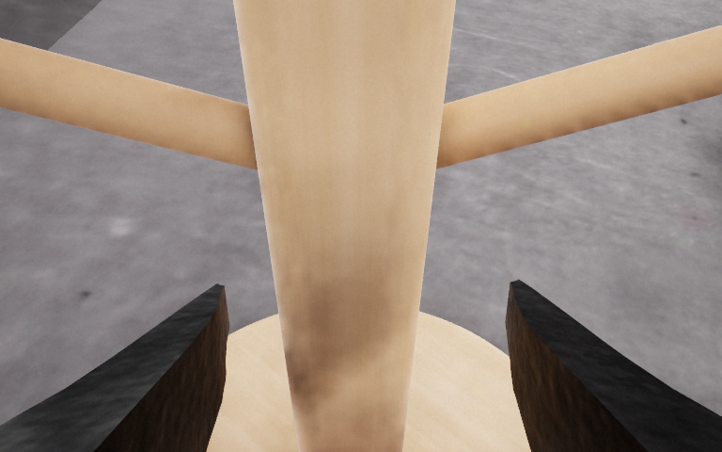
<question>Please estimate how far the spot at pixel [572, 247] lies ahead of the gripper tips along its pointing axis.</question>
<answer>13.8 centimetres</answer>
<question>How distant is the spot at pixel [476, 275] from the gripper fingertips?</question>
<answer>14.6 centimetres</answer>
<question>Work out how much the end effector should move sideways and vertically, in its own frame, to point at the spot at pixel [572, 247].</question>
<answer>right by 9.6 centimetres, then down by 6.2 centimetres</answer>
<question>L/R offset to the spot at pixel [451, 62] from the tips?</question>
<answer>right by 6.1 centimetres</answer>
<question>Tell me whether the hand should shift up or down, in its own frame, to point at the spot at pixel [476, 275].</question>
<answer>down</answer>
